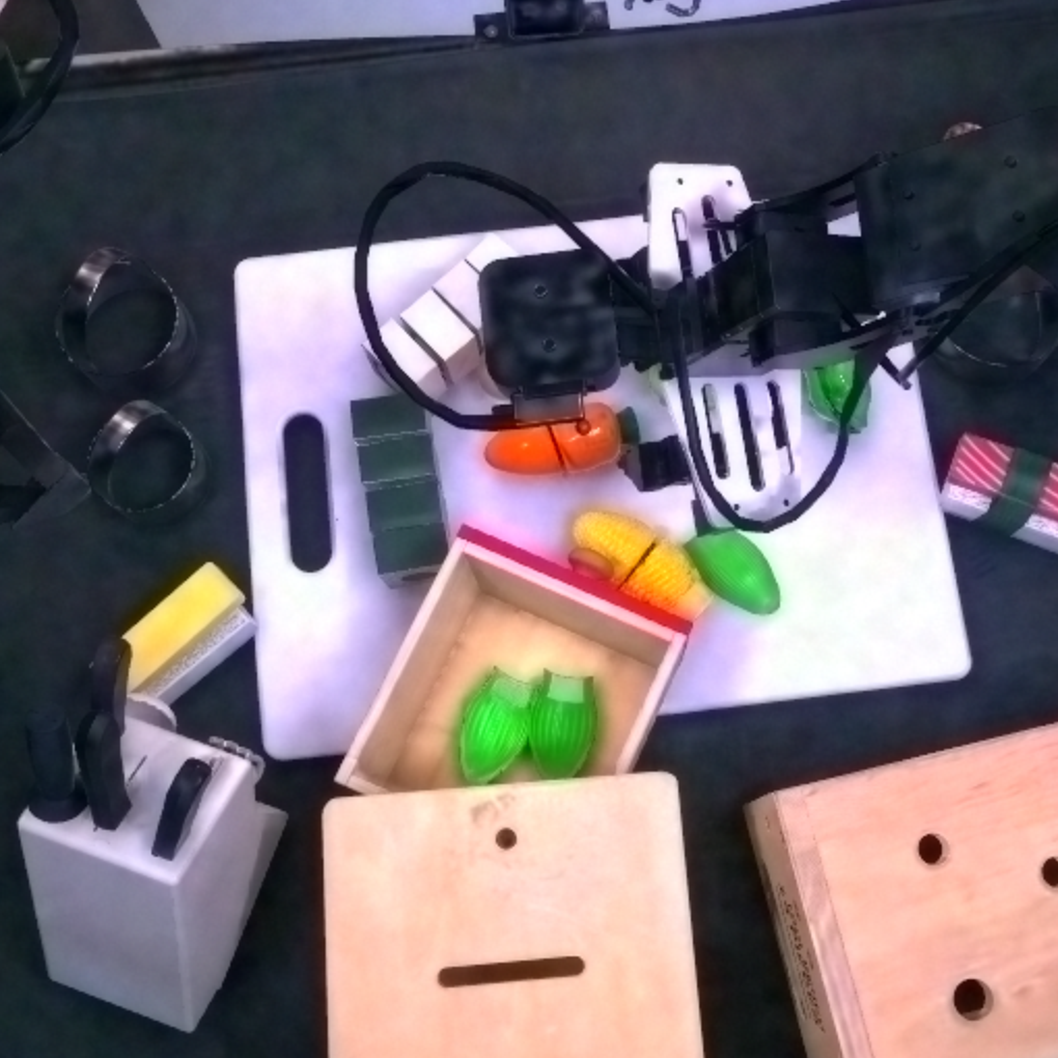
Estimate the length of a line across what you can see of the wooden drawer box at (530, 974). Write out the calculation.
True size: about 15.0 cm
Edges: (327, 991), (694, 961)
Size in pixels = sqrt((694 - 327)^2 + (991 - 961)^2) = 368 px
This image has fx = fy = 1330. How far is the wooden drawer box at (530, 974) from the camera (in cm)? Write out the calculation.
Distance = focal length * true size / size in pixels = 1330 * 15.0 / 368 = 54.2 cm
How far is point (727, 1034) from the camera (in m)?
0.64
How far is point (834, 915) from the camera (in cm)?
53.1
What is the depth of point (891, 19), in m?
0.77
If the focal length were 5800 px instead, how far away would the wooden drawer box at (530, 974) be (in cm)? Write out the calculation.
Distance = focal length * true size / size in pixels = 5800 * 15.0 / 368 = 236.4 cm
